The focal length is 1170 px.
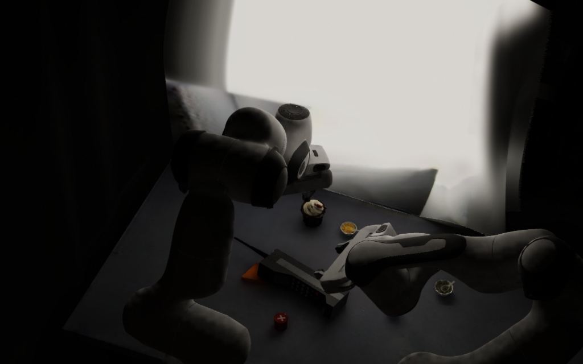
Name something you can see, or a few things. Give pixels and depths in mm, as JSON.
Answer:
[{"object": "brown chocolate dessert", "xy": [318, 210], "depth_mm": 2806}, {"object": "orange triangle block", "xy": [249, 277], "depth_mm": 2721}, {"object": "black handheld electronics", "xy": [290, 271], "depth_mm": 2690}]

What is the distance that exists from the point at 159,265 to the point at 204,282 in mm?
657

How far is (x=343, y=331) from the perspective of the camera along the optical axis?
264.5 cm

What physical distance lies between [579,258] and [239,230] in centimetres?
98.6

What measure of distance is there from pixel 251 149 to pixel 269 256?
2.103 ft

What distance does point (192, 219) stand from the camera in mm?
2069

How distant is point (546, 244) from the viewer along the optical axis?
81.14 inches

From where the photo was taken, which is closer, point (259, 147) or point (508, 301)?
point (259, 147)

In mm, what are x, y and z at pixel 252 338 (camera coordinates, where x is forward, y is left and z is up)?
(2625, 87, -351)

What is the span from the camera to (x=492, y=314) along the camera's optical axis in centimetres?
269.2

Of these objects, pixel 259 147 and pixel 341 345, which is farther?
pixel 341 345

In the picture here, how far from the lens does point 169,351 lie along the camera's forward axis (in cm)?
219.4

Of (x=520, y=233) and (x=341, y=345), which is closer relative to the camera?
(x=520, y=233)

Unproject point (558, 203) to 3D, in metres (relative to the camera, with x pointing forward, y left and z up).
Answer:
(2.927, -0.668, -0.053)

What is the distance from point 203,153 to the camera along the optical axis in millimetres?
2113

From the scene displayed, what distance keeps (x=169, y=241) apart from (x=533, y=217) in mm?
895

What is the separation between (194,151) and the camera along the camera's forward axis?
211.9cm

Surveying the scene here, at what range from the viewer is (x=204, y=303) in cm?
268.5
